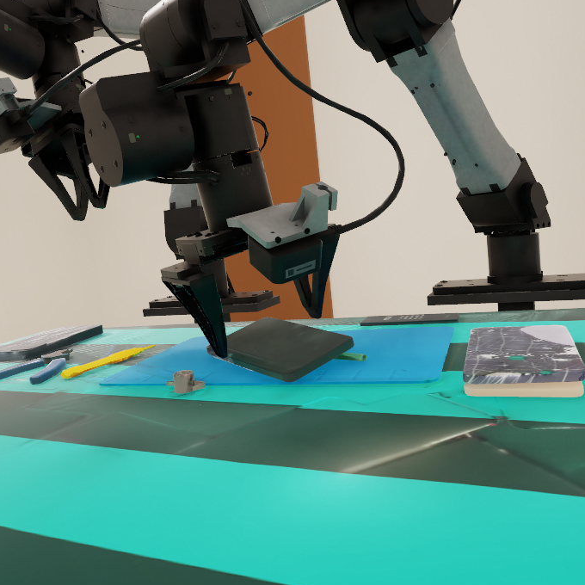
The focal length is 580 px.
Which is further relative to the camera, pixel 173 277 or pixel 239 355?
pixel 239 355

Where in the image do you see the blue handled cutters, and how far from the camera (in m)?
(53,366), 0.574 m

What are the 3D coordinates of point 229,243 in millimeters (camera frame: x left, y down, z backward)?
(49, -38, -451)

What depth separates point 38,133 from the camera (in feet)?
2.072

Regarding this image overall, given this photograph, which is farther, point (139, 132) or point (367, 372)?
point (367, 372)

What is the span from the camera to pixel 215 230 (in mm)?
466

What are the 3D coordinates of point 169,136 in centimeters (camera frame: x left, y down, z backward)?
(8.7, -11.0, -41.0)

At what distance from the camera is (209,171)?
1.435 feet

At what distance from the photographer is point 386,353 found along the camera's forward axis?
0.499 m

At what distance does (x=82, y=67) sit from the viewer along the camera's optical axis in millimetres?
542

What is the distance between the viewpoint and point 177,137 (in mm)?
414

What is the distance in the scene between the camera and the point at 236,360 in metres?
0.494

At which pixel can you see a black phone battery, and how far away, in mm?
(382, 318), 658 mm

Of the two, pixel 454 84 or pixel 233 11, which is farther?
pixel 454 84

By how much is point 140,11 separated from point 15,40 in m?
0.236

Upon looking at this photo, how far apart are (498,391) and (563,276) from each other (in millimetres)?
431

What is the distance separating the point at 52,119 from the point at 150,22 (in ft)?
0.774

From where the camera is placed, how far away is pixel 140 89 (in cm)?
40.7

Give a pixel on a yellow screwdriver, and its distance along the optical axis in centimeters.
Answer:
(74, 369), 54.4 centimeters

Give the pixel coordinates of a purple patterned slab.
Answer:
[549,360]

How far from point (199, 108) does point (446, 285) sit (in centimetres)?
44.7
